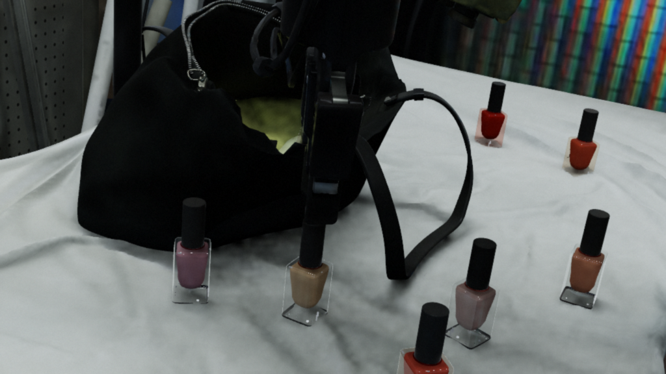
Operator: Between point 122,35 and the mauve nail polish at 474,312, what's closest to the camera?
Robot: The mauve nail polish at 474,312.
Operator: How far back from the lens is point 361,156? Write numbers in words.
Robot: Six hundred forty-eight millimetres.
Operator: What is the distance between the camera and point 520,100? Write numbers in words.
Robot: One thousand two hundred forty-seven millimetres.
